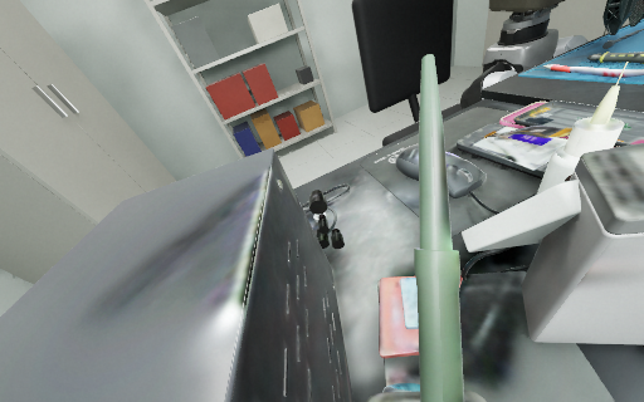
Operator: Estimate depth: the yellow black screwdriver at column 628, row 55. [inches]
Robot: It's about 13.2 in away.
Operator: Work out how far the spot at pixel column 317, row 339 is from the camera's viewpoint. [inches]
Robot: Roughly 4.6 in from the viewpoint.
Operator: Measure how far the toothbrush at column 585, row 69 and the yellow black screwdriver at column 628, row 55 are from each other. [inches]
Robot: I get 2.1 in.
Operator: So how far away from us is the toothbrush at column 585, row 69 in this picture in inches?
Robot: Depth: 13.7 in.
